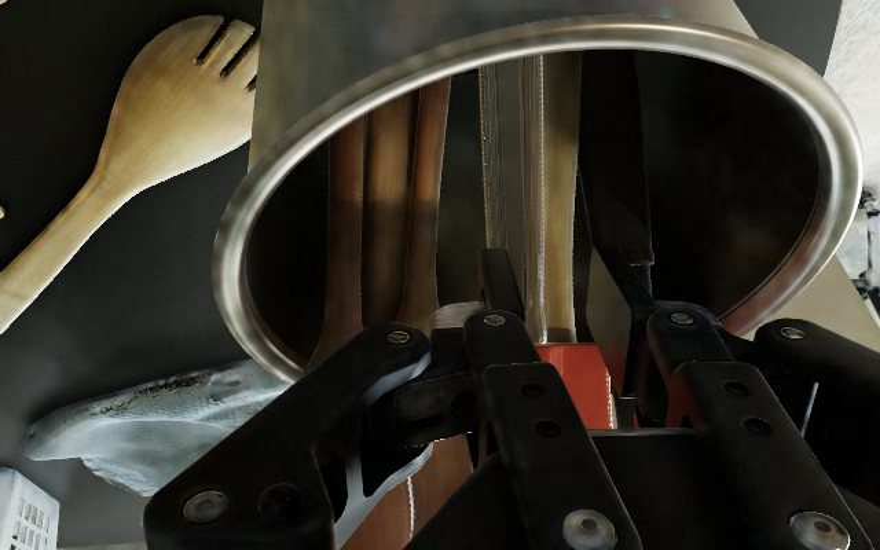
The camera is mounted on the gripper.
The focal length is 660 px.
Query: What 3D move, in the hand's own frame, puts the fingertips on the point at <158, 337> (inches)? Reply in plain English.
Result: In the gripper frame, the offset from the fingertips to the point at <158, 337> is 8.5 in left, 6.0 in down and 9.2 in forward.
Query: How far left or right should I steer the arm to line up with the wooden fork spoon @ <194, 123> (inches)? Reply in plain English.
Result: In the left-right direction, the wooden fork spoon @ <194, 123> is displaced from the claw by 5.3 in left.
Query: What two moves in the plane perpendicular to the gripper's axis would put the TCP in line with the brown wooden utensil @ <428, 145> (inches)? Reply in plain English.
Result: To line the gripper up with the brown wooden utensil @ <428, 145> in its own frame, it should move 1.2 in left and 1.1 in up.
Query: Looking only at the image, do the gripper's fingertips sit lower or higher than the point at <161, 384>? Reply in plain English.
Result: In the image, the gripper's fingertips appear higher than the point at <161, 384>.
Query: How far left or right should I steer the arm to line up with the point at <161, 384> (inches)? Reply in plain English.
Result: In the left-right direction, the point at <161, 384> is displaced from the claw by 9.0 in left.
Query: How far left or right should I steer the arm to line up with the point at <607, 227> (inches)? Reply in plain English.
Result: In the left-right direction, the point at <607, 227> is displaced from the claw by 0.9 in right.
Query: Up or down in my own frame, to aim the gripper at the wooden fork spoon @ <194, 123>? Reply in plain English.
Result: In the gripper's frame, pointing straight at the wooden fork spoon @ <194, 123> requires the gripper to move up.
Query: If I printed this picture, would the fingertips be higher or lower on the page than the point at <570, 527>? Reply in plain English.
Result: In the picture, the fingertips appear higher than the point at <570, 527>.
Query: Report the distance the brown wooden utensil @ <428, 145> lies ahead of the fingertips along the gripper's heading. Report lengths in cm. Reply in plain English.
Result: For the fingertips to be even with the brown wooden utensil @ <428, 145>, the arm must advance 3.1 cm.
